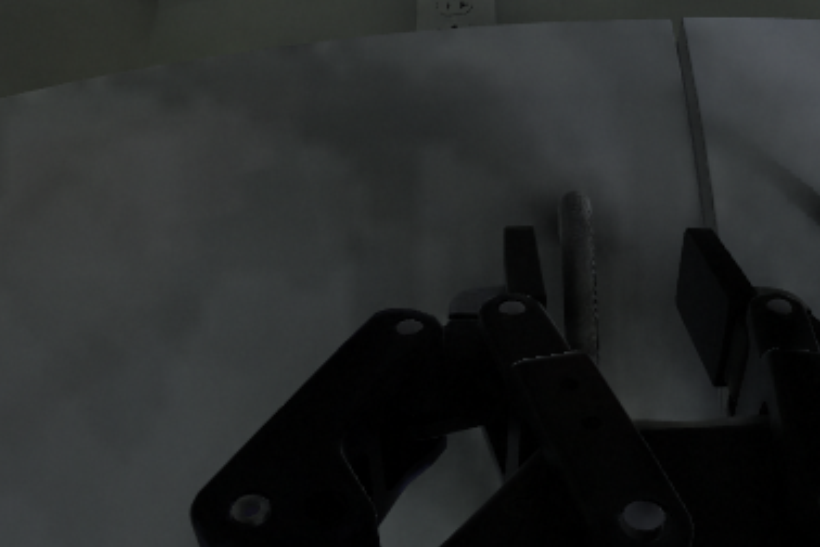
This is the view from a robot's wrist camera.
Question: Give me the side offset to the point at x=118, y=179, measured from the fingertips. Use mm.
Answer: left: 156 mm

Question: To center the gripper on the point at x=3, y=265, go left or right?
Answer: left

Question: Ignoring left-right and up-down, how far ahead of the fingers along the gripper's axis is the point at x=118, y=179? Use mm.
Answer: 60 mm

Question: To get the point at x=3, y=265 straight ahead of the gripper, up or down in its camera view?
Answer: down

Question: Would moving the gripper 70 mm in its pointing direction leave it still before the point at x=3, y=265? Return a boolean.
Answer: false

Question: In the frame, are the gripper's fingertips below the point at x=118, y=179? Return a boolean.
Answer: true

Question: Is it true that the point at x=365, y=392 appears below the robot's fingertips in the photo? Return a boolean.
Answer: true

